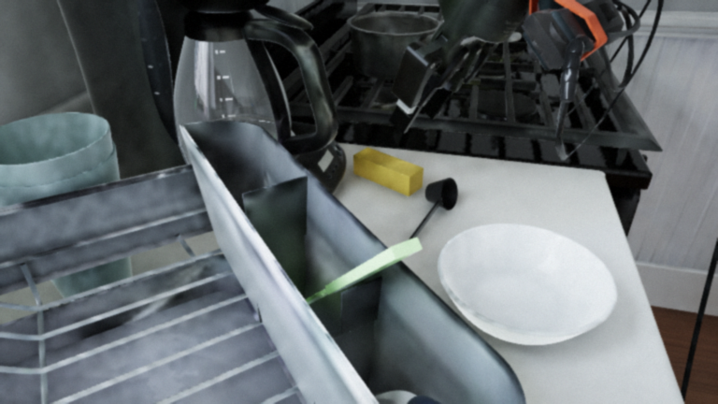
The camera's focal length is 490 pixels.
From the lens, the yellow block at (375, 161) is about 0.574 metres away.
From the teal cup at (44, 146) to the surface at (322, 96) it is 0.237 metres.
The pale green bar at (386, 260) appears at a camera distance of 0.183 metres.
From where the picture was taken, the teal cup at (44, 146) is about 0.389 metres away.
